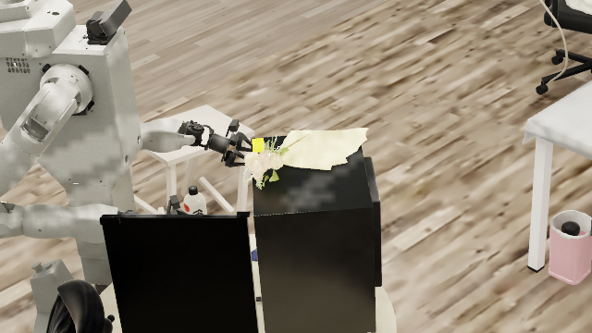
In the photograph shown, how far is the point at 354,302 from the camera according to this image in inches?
126.61

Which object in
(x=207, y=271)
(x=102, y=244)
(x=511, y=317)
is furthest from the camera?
(x=511, y=317)

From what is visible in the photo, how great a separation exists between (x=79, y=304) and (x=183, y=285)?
0.302 meters

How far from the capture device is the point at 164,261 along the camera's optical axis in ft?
10.282

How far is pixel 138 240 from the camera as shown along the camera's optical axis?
10.173 ft

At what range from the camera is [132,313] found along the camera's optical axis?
325.0 cm

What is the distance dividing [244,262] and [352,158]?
0.451 meters

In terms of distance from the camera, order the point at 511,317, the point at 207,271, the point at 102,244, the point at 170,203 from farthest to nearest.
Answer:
the point at 511,317
the point at 102,244
the point at 170,203
the point at 207,271

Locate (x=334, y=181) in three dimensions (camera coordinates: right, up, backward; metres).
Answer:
(0.110, -0.044, -3.144)

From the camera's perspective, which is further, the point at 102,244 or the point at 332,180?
the point at 102,244

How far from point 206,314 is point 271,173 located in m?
0.461

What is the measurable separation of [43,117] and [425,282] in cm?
206.1

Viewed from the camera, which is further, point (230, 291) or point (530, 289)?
point (530, 289)

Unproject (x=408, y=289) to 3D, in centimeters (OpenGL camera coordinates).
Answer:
(47.2, -51.8, -459.3)

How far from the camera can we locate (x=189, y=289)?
318.3cm

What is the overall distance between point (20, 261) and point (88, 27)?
200.6cm

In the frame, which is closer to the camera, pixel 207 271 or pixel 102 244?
pixel 207 271

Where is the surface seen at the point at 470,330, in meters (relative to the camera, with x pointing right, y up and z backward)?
(0.695, -0.654, -4.359)

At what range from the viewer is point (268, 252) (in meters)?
3.096

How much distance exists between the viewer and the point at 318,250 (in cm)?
310.2

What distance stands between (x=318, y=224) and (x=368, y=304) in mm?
335

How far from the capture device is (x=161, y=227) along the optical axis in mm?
3069

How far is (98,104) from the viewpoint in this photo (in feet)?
10.805
